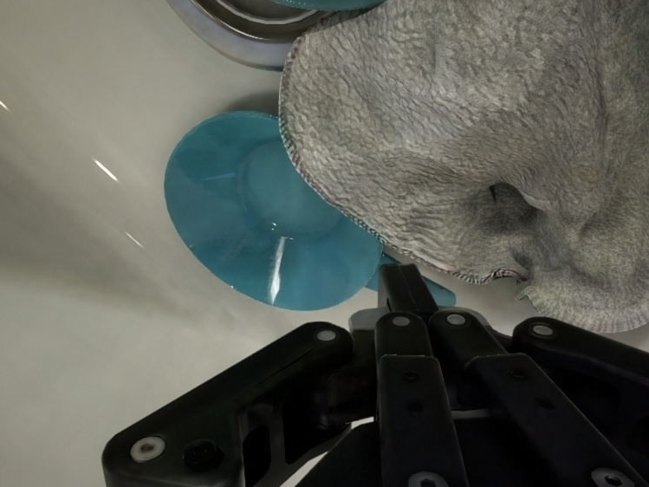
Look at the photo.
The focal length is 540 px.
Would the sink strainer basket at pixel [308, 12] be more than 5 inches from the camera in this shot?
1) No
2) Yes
2)

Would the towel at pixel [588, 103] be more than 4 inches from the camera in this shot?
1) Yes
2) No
1)

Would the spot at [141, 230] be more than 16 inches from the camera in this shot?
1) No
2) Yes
1)

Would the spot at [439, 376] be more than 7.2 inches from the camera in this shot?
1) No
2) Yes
1)

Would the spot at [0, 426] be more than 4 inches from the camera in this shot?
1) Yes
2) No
1)

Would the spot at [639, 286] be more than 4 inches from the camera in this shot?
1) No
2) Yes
2)

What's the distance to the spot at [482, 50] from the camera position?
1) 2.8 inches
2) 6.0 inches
2)

